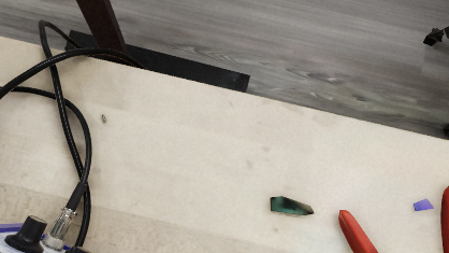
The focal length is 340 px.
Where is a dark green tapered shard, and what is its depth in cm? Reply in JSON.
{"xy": [284, 205], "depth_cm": 30.5}
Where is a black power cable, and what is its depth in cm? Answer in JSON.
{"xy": [13, 84], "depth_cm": 29.2}
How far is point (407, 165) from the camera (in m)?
0.317
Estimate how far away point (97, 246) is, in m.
0.304
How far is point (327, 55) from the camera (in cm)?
132.3
